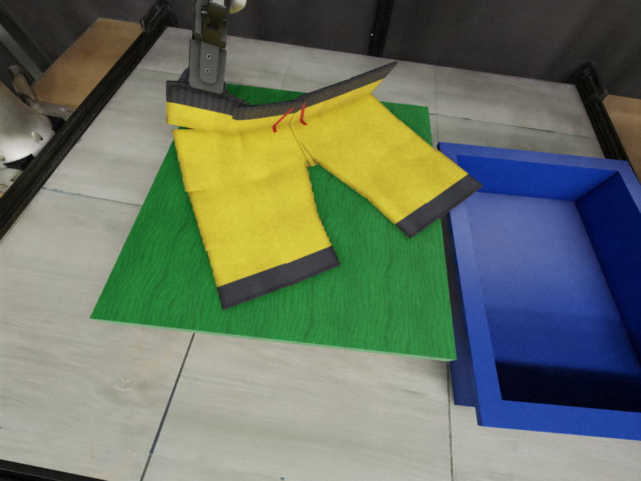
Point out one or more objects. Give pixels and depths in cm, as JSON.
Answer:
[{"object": "board", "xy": [377, 277], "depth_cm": 31.4}, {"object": "shorts", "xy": [265, 176], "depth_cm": 36.3}]

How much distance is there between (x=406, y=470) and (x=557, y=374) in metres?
0.215

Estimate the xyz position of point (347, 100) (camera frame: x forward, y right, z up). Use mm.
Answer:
(423, 39, 207)

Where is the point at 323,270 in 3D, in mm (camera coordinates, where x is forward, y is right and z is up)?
(309, 3, -33)

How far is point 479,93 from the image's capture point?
0.591 m

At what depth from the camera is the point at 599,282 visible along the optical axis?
1.321 ft

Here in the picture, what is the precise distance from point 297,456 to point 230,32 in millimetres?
855

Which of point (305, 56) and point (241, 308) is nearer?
point (241, 308)

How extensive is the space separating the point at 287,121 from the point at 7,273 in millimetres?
413

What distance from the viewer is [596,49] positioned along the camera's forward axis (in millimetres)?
605

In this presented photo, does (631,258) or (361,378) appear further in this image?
(631,258)

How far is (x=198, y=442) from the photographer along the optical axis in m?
0.297

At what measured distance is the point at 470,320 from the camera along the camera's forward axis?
11.52 inches

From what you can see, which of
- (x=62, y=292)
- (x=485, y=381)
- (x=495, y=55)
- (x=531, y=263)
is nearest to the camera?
(x=485, y=381)

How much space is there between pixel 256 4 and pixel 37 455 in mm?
842

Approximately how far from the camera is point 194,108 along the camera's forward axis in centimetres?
31.9

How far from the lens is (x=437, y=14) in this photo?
63.2cm

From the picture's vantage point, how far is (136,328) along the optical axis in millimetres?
345
